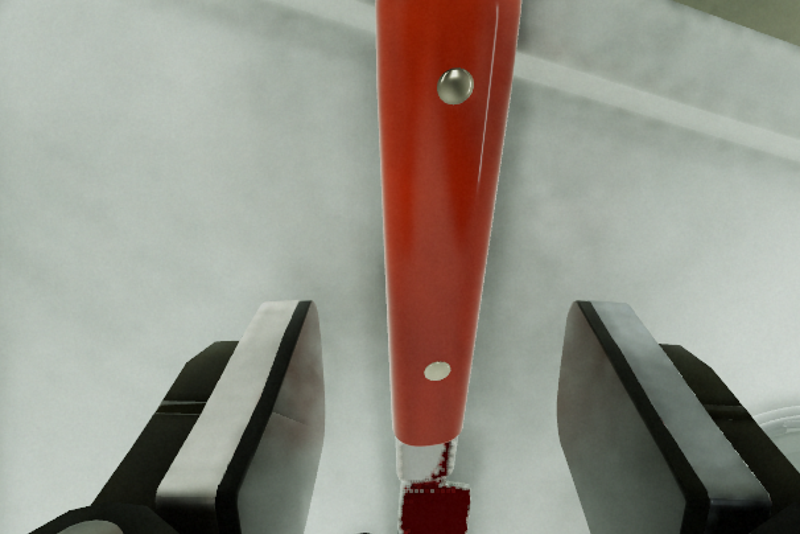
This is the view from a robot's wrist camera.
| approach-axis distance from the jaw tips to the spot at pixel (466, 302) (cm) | 1.5 |
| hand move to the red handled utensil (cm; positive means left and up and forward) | 0.0, 2.2, 0.9 |
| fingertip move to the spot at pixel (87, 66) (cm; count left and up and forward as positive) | 5.8, 3.6, 3.4 |
